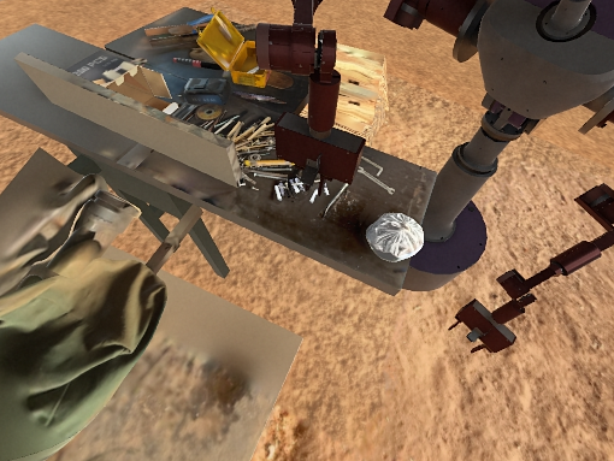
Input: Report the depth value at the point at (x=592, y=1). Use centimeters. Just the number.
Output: 48.4
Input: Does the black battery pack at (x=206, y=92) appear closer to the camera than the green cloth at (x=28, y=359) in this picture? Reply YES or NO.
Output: NO.
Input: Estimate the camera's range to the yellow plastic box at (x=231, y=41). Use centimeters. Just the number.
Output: 87.2
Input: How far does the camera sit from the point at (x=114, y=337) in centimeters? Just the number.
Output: 57.3
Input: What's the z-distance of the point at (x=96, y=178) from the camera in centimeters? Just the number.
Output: 74.6
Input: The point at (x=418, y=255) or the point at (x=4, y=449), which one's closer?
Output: point at (x=4, y=449)
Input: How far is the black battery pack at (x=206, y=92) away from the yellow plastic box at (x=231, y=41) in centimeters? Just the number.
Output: 23.0
